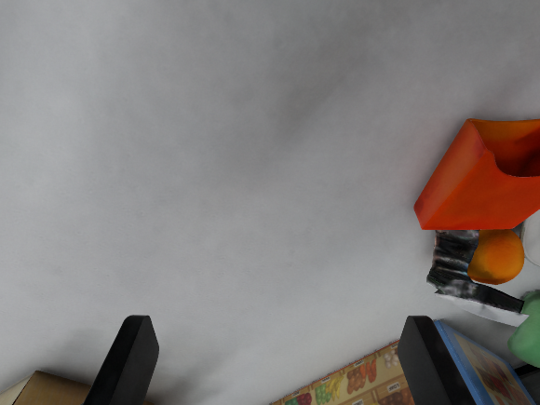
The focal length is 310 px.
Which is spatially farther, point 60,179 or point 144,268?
point 144,268

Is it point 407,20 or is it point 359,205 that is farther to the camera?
point 359,205

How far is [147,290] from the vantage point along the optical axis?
0.23 metres

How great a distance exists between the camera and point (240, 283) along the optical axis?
0.24m

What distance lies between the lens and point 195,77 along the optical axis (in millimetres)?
138

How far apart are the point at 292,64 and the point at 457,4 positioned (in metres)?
0.07

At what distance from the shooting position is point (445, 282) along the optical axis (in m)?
0.21

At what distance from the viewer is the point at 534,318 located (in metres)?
0.27

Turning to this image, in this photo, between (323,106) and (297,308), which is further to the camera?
(297,308)

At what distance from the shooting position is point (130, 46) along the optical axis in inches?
5.04

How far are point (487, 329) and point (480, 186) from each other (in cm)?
26.3

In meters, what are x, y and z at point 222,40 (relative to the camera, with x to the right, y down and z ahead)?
(-0.020, -0.069, 0.130)

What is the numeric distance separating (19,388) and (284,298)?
254 millimetres

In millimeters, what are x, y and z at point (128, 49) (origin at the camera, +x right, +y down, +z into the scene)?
(-60, -64, 129)

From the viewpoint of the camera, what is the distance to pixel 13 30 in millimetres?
121

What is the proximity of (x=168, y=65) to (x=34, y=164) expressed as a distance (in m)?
0.09

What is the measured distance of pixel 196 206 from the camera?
7.32 inches
